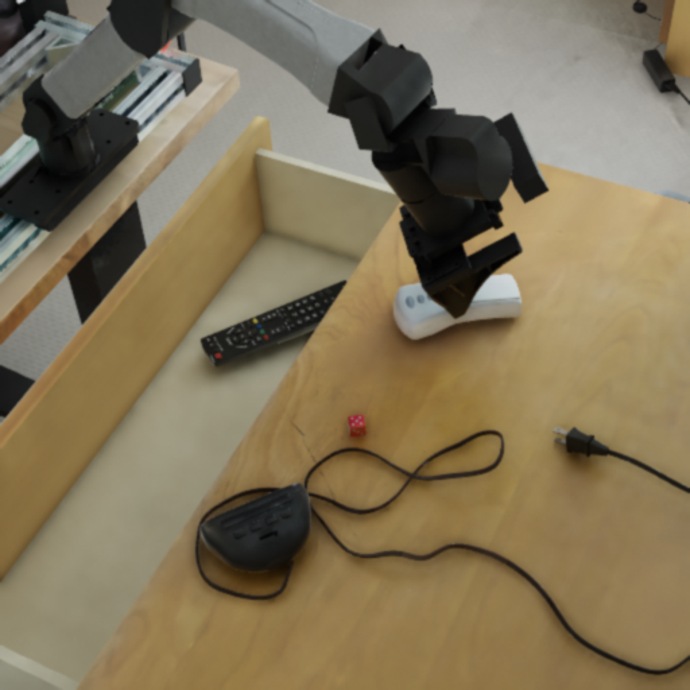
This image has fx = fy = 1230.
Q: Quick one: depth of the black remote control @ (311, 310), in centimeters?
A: 157 cm.
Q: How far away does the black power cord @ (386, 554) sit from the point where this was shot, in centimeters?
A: 109 cm.
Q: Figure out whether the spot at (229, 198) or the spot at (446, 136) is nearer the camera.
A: The spot at (446, 136).
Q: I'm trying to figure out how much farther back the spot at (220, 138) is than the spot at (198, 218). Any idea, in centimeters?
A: 121 cm.
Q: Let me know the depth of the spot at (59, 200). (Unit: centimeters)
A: 144 cm.
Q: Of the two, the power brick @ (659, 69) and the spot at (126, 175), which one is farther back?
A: The power brick @ (659, 69).
